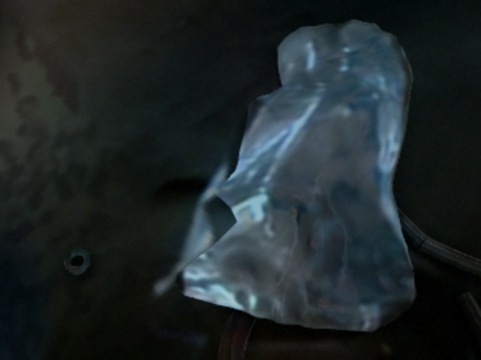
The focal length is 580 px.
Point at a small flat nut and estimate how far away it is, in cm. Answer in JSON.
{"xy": [85, 256], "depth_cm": 34.4}
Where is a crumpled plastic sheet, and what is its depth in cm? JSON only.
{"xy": [345, 260], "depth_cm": 31.0}
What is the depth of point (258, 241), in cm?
28.8
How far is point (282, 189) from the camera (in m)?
0.309
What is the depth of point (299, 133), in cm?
31.6
